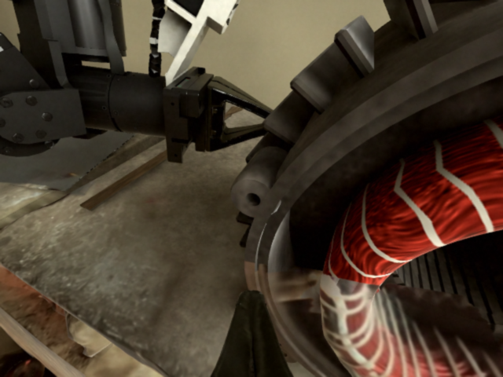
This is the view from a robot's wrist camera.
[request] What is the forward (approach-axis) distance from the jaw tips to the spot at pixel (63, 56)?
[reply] 17.9 cm
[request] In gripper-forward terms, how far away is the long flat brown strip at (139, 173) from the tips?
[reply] 30.0 cm
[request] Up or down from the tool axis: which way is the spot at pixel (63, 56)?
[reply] up
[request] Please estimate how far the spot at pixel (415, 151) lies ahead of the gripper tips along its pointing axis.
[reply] 3.4 cm
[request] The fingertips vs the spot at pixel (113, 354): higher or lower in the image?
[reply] higher
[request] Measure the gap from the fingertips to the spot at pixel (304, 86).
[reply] 8.2 cm
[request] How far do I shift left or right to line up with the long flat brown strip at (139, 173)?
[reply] 17.7 cm left
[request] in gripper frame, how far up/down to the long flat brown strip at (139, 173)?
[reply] 9.8 cm down
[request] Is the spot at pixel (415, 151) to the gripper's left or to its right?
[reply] right
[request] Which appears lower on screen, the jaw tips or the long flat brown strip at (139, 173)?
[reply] the jaw tips
